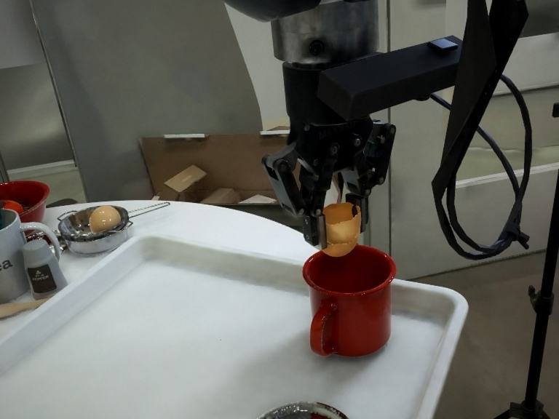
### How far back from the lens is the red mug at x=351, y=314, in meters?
About 0.529 meters.

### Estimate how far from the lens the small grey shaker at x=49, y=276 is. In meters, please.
About 0.706 meters.

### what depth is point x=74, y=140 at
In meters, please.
About 1.149 meters.

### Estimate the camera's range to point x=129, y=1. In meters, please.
About 1.234 meters.

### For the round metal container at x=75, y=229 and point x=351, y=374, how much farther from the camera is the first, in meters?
About 0.306 meters.

